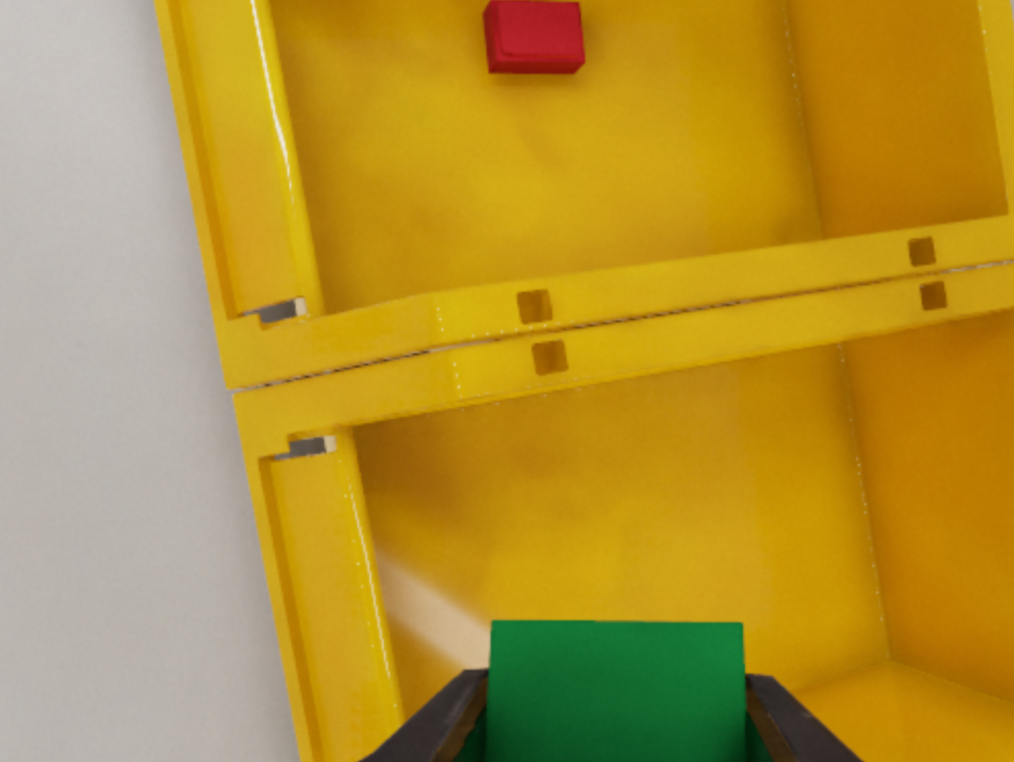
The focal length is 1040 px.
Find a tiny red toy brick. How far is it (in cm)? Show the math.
Position in the image: (561, 31)
Opposite edges: (484, 35), (582, 35)
Apparent span = 582 - 484 = 98 px
Physical span ≈ 2.5 cm
Distance from the camera = focal length * physical span / apparent span = 1040 * 2.5 / 98 = 26.5 cm
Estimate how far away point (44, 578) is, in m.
0.239
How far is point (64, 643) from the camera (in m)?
0.240
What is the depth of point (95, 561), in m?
0.243
